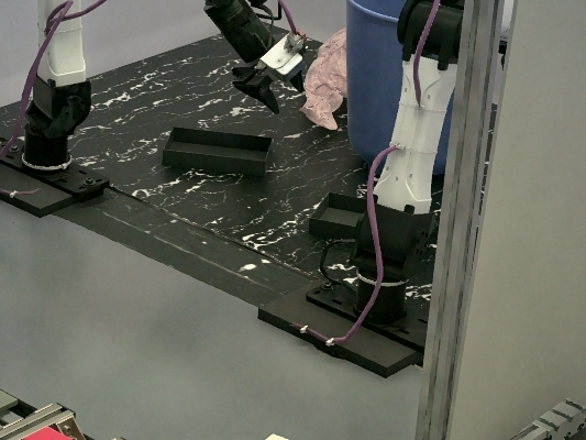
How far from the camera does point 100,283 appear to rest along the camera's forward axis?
2804mm

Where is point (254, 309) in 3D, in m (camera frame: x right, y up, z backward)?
(-0.050, -0.117, -2.766)

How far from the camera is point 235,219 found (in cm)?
300.9

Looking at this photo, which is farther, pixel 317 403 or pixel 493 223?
pixel 317 403

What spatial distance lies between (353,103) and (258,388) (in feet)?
2.300

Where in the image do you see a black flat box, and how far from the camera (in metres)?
[212,156], 3.142 metres

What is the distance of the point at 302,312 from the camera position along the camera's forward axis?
8.970ft

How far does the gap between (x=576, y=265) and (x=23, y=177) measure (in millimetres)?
899

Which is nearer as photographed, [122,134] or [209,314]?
[209,314]

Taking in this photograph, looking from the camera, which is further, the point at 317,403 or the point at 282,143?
the point at 282,143

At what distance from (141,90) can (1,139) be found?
0.296 metres

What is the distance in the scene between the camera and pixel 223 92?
11.265 ft

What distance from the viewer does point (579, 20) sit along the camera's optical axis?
7.681 ft

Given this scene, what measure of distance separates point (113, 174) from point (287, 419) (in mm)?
718

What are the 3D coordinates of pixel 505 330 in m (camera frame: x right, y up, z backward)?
(0.241, -0.125, -2.410)

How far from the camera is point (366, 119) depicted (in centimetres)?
313.8

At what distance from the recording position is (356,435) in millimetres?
2500

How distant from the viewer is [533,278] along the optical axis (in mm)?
2437
